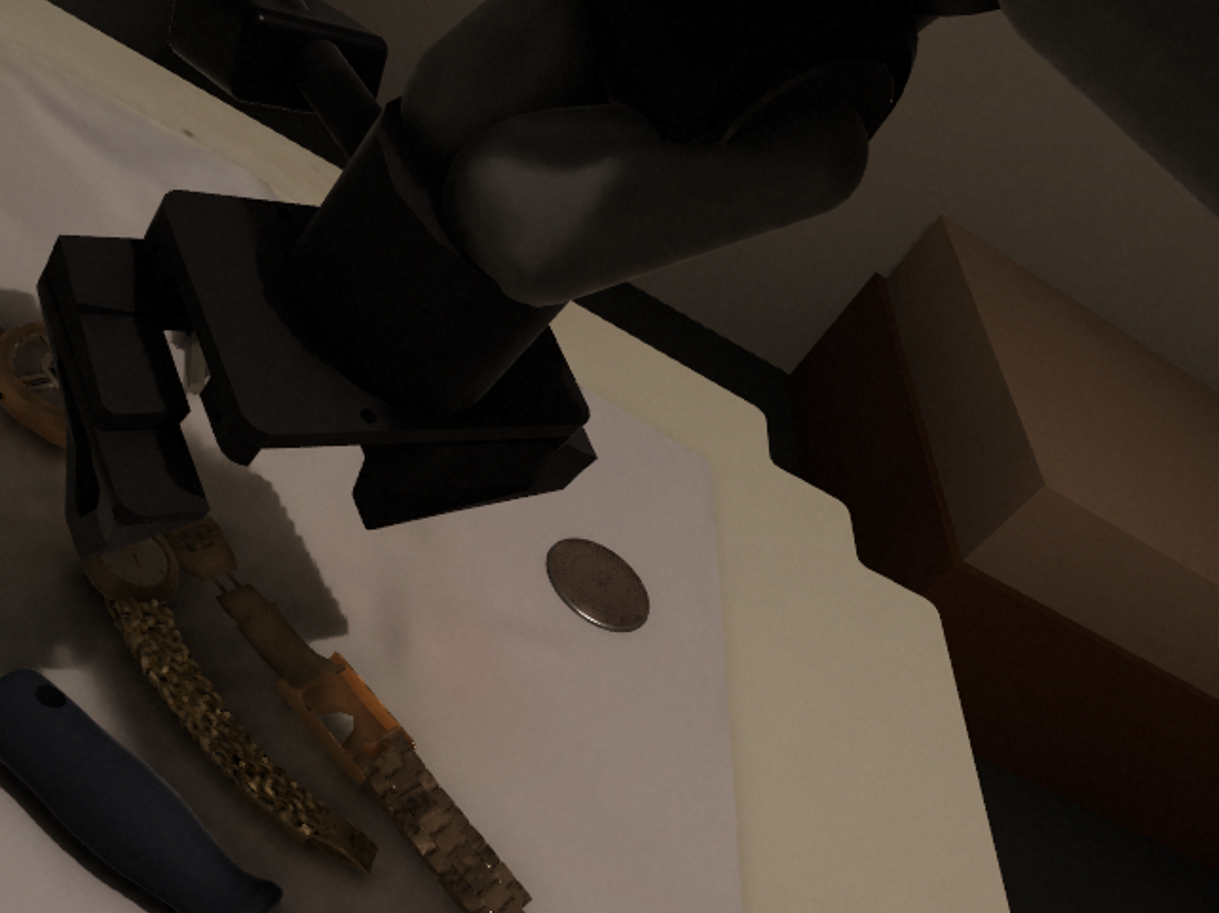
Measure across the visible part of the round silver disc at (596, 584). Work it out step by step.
Physical size ≈ 5.2 cm
Endpoints: (555, 543), (639, 627)
Apparent size = √((639 − 555)² + (627 − 543)²) = 119 px
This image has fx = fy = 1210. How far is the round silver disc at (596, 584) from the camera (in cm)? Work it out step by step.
Distance = focal length × physical size / apparent size = 1210 × 5.2 / 119 = 52.9 cm
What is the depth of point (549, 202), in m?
0.236
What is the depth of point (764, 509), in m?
0.655
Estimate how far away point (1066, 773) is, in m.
2.061
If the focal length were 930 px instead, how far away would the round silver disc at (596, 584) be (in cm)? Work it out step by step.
Distance = focal length × physical size / apparent size = 930 × 5.2 / 119 = 40.6 cm
